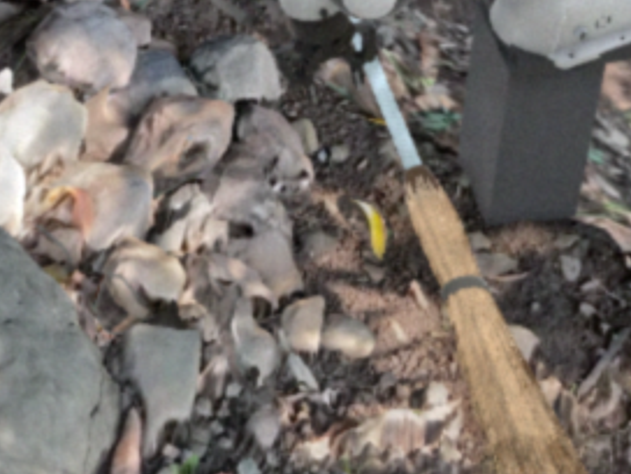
The range from the camera to the broom at (511, 426) is 8 feet.
The real-world distance between the broom at (511, 426) and the large grey rock at (8, 456) is approximately 2 feet.
The distance from the camera to the large grey rock at (8, 456) is 7 feet.
